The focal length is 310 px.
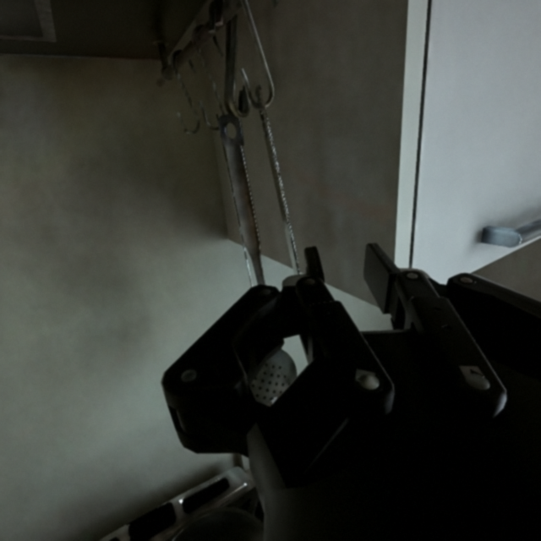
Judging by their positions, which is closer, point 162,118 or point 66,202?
point 66,202

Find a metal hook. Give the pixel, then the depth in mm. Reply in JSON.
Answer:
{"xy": [245, 112], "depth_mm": 228}

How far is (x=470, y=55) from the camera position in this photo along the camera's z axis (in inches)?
8.66

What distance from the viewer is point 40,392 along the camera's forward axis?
434mm

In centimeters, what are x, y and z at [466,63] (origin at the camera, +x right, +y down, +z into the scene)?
(14.0, -14.8, 22.0)

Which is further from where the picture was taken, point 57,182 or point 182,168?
point 182,168

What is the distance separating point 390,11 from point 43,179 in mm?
399

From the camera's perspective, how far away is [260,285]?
12.7cm

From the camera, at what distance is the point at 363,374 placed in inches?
2.96

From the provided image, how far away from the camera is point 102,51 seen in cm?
34.6

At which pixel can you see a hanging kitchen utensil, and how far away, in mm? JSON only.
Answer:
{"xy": [243, 200], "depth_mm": 266}

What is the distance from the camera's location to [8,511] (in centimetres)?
45.5

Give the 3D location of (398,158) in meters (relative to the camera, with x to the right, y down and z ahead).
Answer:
(0.088, -0.077, 0.211)

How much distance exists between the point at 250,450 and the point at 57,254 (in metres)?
0.431

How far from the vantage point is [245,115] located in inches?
8.95

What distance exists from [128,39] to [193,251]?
27.5cm

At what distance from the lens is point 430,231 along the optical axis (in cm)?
25.2

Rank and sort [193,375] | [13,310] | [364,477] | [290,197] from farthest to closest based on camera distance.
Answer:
[13,310], [290,197], [193,375], [364,477]

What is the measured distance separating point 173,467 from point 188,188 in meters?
0.521
